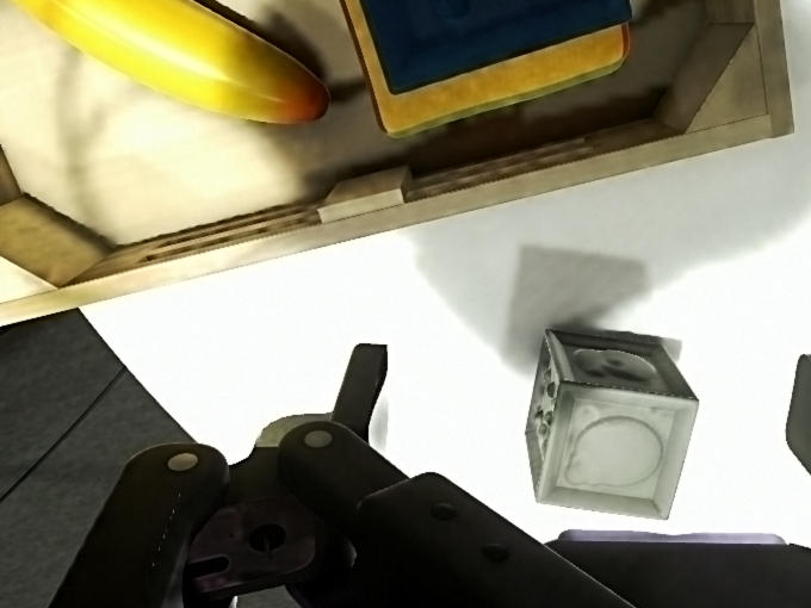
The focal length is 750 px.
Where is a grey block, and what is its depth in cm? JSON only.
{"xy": [584, 405], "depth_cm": 28.7}
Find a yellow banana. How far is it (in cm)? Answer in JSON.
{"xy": [124, 30], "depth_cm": 25.5}
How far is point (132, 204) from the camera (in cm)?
31.0
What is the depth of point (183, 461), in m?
0.106
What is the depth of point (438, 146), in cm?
30.2
